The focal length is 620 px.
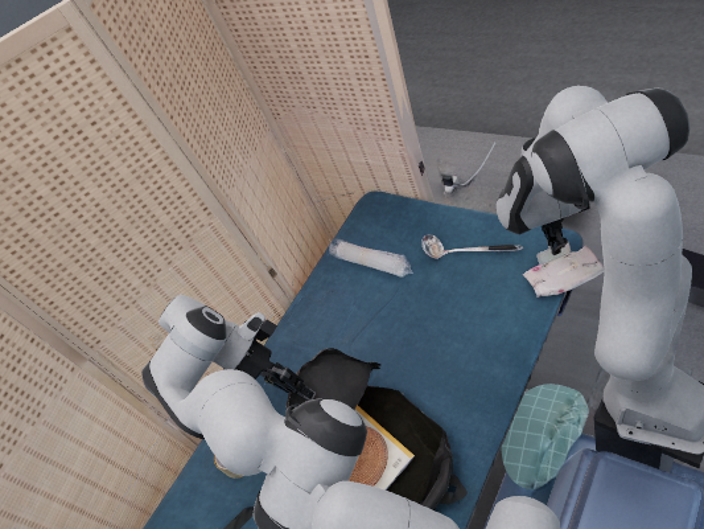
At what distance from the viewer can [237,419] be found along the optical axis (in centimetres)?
87.1

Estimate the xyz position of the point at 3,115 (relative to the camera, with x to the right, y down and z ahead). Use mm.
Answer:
(-648, -276, 1162)

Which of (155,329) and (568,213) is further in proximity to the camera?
(155,329)

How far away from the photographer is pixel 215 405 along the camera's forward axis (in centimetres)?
90.6

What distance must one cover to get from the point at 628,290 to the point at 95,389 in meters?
1.27

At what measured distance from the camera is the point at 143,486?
5.635ft

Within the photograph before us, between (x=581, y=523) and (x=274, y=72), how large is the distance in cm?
136.4

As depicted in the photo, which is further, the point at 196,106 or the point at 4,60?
the point at 196,106

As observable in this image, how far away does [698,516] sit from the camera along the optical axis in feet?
3.68

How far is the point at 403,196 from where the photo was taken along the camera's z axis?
192.4 cm

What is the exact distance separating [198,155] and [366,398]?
2.322 ft

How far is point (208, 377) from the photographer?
3.196 feet

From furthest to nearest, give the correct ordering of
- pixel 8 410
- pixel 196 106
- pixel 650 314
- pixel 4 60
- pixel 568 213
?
1. pixel 196 106
2. pixel 8 410
3. pixel 568 213
4. pixel 4 60
5. pixel 650 314

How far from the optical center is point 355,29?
1513 millimetres

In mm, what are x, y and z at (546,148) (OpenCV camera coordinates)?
(271, -162, 859)

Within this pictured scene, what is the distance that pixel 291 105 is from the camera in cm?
184.0

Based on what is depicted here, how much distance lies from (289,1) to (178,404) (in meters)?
1.03
